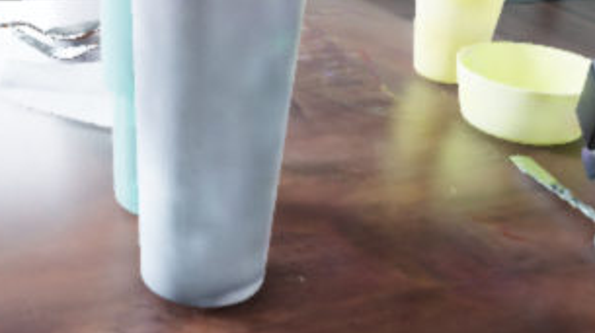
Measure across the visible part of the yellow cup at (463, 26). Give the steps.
Real size ≈ 6.7 cm
Opposite edges: (415, 25), (495, 28)
Size in pixels = √((495 − 415)² + (28 − 25)²) = 80 px
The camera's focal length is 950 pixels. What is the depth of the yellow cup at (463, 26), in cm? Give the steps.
Distance = focal length × real size ÷ size in pixels = 950 × 6.7 ÷ 80 = 79.6 cm
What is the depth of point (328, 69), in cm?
84.5
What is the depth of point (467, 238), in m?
0.584
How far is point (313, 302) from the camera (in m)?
0.508
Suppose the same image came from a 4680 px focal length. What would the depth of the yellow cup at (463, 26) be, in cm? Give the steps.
Distance = focal length × real size ÷ size in pixels = 4680 × 6.7 ÷ 80 = 391.9 cm
